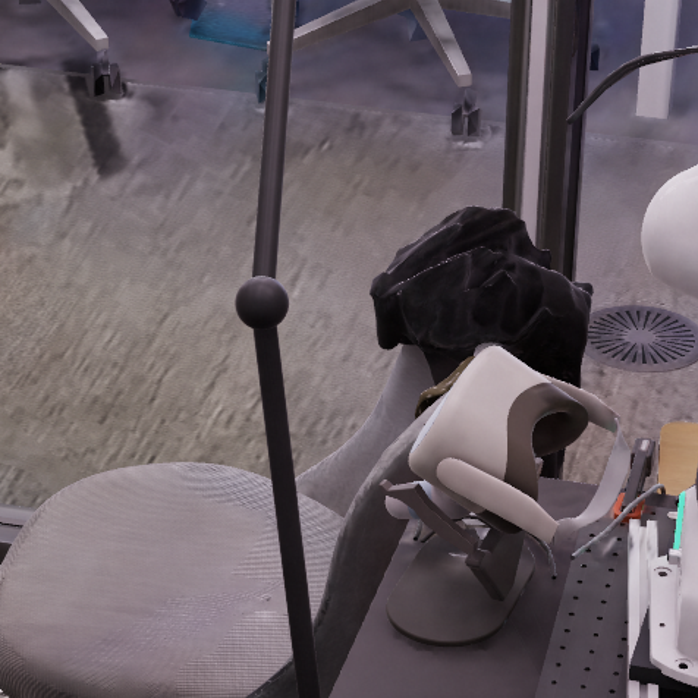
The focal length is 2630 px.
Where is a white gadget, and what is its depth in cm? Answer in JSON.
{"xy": [483, 414], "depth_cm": 222.7}
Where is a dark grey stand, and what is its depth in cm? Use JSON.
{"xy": [462, 606], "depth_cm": 234.3}
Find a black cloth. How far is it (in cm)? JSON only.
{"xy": [461, 277], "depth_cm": 278.6}
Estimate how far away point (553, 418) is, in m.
2.343
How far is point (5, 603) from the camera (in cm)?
292.1
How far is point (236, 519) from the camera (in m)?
3.076
